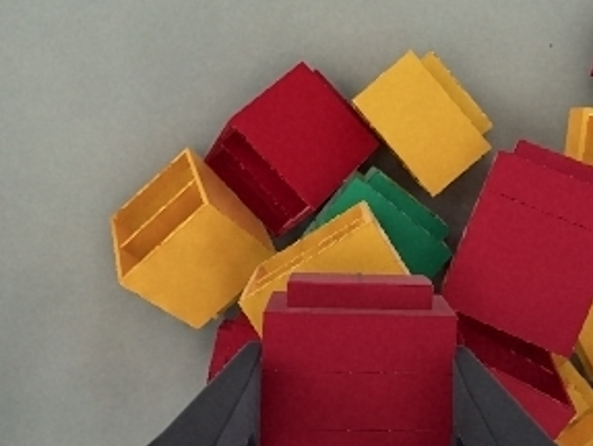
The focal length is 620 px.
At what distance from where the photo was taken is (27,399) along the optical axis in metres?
0.207

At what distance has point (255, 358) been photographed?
10.1 cm

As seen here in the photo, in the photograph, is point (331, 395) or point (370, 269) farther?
point (370, 269)

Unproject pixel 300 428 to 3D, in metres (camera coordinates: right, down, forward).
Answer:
(0.001, 0.033, 0.104)

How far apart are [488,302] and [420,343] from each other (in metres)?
0.045

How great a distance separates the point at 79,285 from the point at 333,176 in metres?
0.090

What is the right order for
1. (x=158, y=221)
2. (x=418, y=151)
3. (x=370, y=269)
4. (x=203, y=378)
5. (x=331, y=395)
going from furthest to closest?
1. (x=203, y=378)
2. (x=158, y=221)
3. (x=418, y=151)
4. (x=370, y=269)
5. (x=331, y=395)

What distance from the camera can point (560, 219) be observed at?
13.5 cm

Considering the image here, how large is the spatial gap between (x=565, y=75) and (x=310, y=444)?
0.436 ft

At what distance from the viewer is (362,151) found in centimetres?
16.9

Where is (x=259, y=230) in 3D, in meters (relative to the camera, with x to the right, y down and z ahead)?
(-0.010, 0.002, 0.183)

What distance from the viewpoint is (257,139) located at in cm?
15.9

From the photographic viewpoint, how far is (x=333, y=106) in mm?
169

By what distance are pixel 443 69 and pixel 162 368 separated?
125 millimetres

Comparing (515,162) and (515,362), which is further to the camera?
(515,362)

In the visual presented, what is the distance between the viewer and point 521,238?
0.137 meters

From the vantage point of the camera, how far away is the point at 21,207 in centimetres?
19.8
